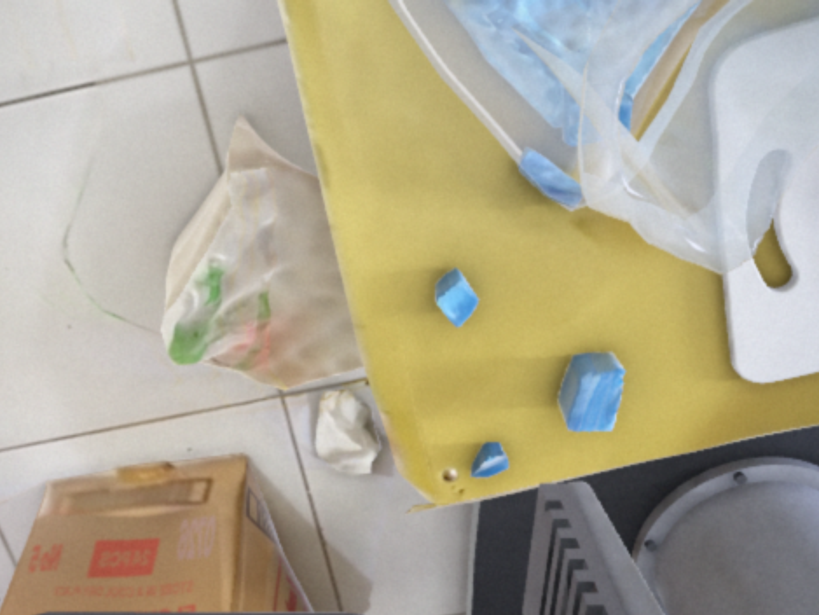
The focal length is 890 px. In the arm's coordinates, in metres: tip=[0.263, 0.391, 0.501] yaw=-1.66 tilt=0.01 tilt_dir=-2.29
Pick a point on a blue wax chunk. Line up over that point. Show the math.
Blue wax chunk: pixel (451, 289)
Where the gripper would land: (294, 21)
Offset right in the picture ≈ 0.084 m
Offset up in the picture ≈ -0.102 m
Picture right, in the arm's axes = (cos(yaw), sin(yaw)) = (cos(-1.66), sin(-1.66)) = (-0.089, -0.996)
Picture up, in the arm's axes = (-sin(yaw), cos(yaw)) = (0.996, -0.089)
Move = offset right × picture right + offset up × picture up = 0.084 × (-0.089, -0.996) + (-0.102) × (0.996, -0.089) = (-0.109, -0.075) m
New position = tip + move = (0.263, 0.391) + (-0.109, -0.075) = (0.154, 0.316) m
Distance to move = √((-0.109)² + (-0.075)²) = 0.132 m
Lined up before moving (within 0.02 m)? 0.132 ≥ 0.02, so no
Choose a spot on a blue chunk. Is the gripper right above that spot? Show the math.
Blue chunk: pixel (599, 400)
Where the gripper would land: (294, 21)
Offset right in the picture ≈ 0.170 m
Offset up in the picture ≈ -0.167 m
Picture right, in the arm's axes = (cos(yaw), sin(yaw)) = (cos(-1.66), sin(-1.66)) = (-0.089, -0.996)
Picture up, in the arm's axes = (-sin(yaw), cos(yaw)) = (0.996, -0.089)
Move = offset right × picture right + offset up × picture up = 0.170 × (-0.089, -0.996) + (-0.167) × (0.996, -0.089) = (-0.181, -0.154) m
New position = tip + move = (0.263, 0.391) + (-0.181, -0.154) = (0.082, 0.237) m
Distance to move = √((-0.181)² + (-0.154)²) = 0.238 m
Lined up (within 0.02 m)? 0.238 ≥ 0.02, so no
